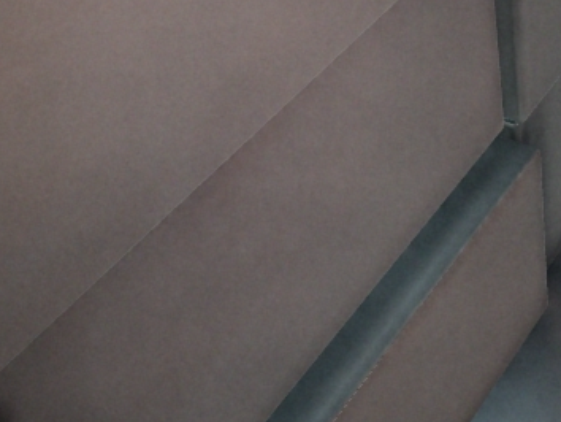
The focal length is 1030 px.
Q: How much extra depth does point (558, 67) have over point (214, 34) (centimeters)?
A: Just about 10.7 centimeters.
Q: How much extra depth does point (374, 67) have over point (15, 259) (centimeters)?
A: Just about 6.0 centimeters.
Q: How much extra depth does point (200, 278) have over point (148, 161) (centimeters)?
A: Just about 2.8 centimeters.
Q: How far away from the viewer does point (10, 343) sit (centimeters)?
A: The depth is 13.1 centimeters.
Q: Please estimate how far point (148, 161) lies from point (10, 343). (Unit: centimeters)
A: Straight line: 2.9 centimeters.
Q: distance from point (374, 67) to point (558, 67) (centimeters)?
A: I get 7.9 centimeters.
